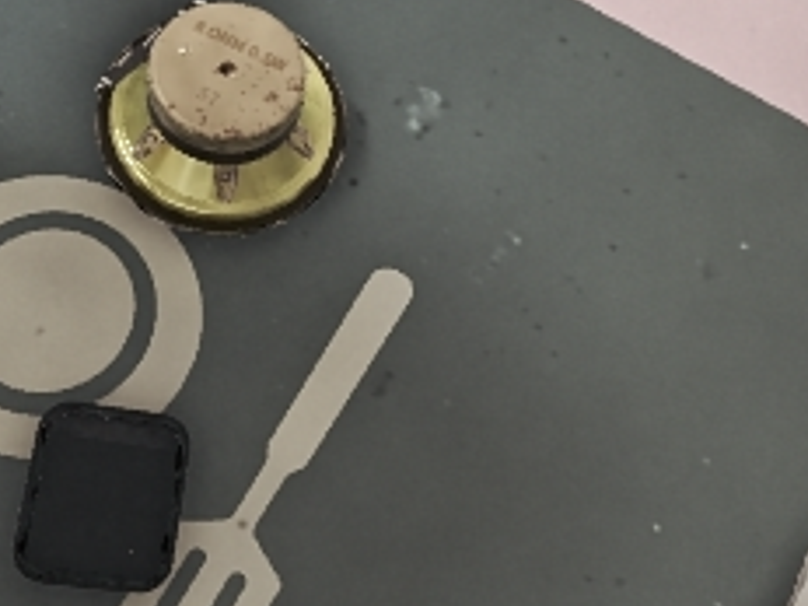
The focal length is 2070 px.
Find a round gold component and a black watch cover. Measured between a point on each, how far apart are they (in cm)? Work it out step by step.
Round gold component: at (285, 141), depth ≈ 48.4 cm
Black watch cover: at (127, 460), depth ≈ 45.6 cm
Difference across the image ≈ 7.7 cm
Depth difference = 48.4 - 45.6 = 2.8 cm
Total distance = √(difference across the image² + depth difference²) = √(7.7² + 2.8²) = 8.2 cm
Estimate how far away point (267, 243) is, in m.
0.49
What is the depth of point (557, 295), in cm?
49.1
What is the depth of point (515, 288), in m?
0.49
